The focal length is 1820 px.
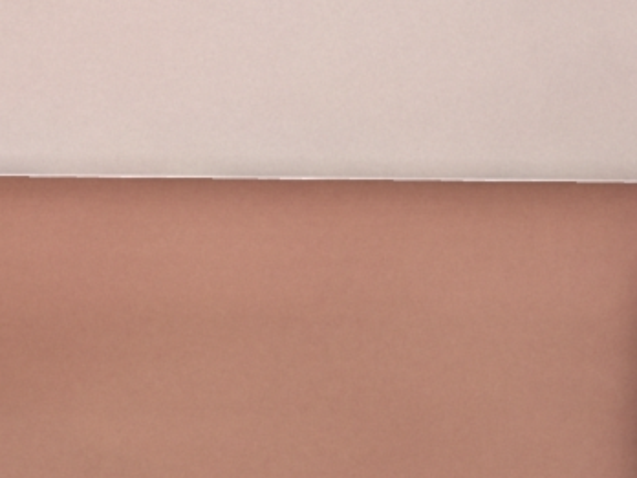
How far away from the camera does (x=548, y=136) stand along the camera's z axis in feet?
0.543

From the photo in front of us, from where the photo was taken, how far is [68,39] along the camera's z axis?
0.521 ft

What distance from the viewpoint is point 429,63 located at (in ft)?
0.533

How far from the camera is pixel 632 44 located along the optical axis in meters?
0.164

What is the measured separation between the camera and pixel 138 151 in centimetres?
16.2

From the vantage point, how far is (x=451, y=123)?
0.164m
